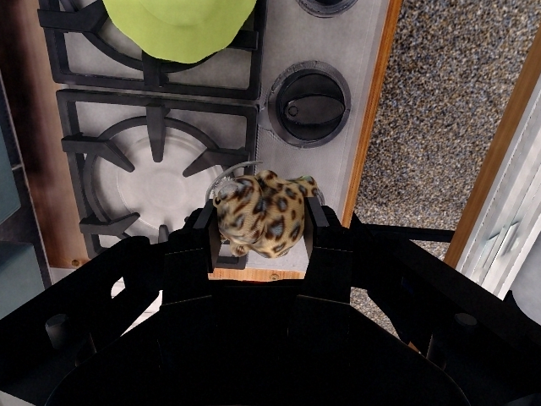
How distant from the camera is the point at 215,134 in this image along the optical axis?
8.58 inches

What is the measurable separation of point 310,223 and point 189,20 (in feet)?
0.439

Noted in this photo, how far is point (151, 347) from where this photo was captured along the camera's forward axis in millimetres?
66

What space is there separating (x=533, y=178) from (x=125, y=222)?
1.029ft

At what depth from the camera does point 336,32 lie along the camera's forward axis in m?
0.195

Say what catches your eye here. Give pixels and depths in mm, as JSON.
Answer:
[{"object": "stove knob", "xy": [321, 107], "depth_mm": 192}, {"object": "spotted cheetah plush", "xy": [278, 217], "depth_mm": 145}]

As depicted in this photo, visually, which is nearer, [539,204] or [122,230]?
[122,230]

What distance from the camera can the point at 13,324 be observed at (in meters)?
0.071

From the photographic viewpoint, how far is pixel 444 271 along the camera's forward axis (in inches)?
3.58

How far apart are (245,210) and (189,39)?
10.8 cm

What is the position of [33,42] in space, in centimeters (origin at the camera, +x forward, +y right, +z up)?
(19.9, -16.4, 11.1)

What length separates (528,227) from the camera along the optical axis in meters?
0.259

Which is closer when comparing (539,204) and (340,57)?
(340,57)

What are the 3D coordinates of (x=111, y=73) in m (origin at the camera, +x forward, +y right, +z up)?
(0.198, -0.109, 0.088)

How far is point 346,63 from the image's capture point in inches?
7.98

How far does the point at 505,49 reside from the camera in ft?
2.313

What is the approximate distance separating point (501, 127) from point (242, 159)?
223 mm

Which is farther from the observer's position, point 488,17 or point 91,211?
point 488,17
